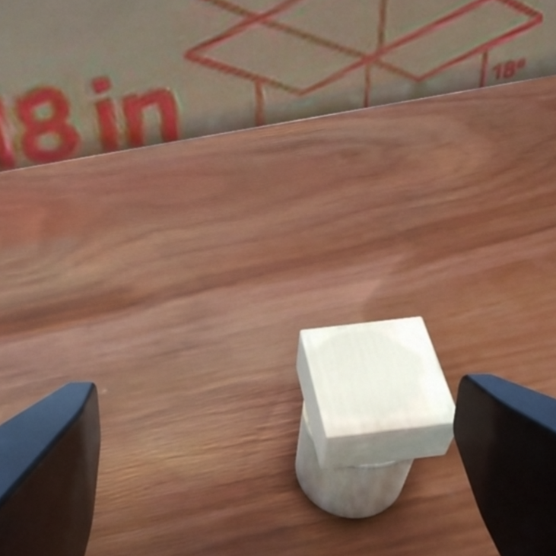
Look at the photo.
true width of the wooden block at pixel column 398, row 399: 1.2 in.
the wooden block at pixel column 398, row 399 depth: 6.3 in.
